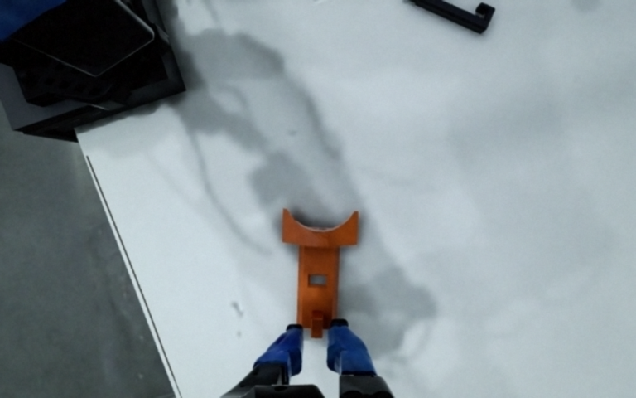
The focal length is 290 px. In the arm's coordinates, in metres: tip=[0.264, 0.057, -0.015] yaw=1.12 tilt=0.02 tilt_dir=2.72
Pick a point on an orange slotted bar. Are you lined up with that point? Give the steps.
Orange slotted bar: at (322, 252)
Spot straight below the gripper: (321, 323)
Offset right in the image ≈ 0.001 m
Offset up in the image ≈ 0.045 m
Image right, in the arm's axes = (cos(yaw), sin(yaw)) = (cos(1.12), sin(1.12)) = (0.436, 0.900)
Image up, in the arm's axes = (-sin(yaw), cos(yaw)) = (-0.900, 0.436)
Move = offset right × image right + offset up × image up = 0.001 × (0.436, 0.900) + 0.045 × (-0.900, 0.436) = (-0.040, 0.021) m
New position = tip + move = (0.264, 0.057) + (-0.040, 0.021) = (0.224, 0.078) m
Distance to move = √((-0.040)² + 0.021²) = 0.045 m
Lined up (within 0.02 m)? 0.045 ≥ 0.02, so no
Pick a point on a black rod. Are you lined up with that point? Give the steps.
Black rod: at (475, 22)
Spot straight below the gripper: (321, 323)
Offset right in the image ≈ 0.101 m
Offset up in the image ≈ 0.198 m
Image right, in the arm's axes = (cos(yaw), sin(yaw)) = (cos(1.12), sin(1.12)) = (0.436, 0.900)
Image up, in the arm's axes = (-sin(yaw), cos(yaw)) = (-0.900, 0.436)
Move = offset right × image right + offset up × image up = 0.101 × (0.436, 0.900) + 0.198 × (-0.900, 0.436) = (-0.134, 0.177) m
New position = tip + move = (0.264, 0.057) + (-0.134, 0.177) = (0.130, 0.234) m
Distance to move = √((-0.134)² + 0.177²) = 0.222 m
Lined up (within 0.02 m)? 0.222 ≥ 0.02, so no
